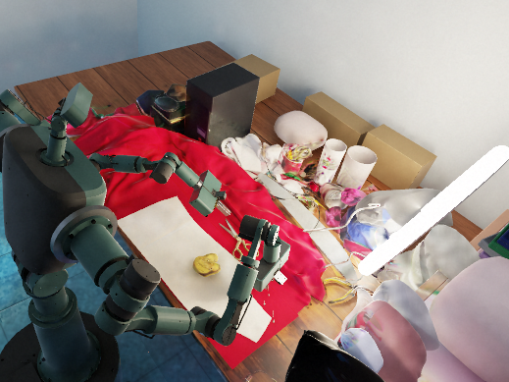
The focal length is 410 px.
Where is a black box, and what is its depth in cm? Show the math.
Pixel: (204, 112)
Opposite edges: (171, 84), (252, 117)
Size in pixels = √((252 - 171)² + (117 - 84)²) = 87 px
Physical size ≈ 38.4 cm
Distance = focal length × physical size / size in pixels = 410 × 38.4 / 87 = 181.0 cm
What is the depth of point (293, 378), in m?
0.77
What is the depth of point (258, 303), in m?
1.28
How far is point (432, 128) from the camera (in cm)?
169.0
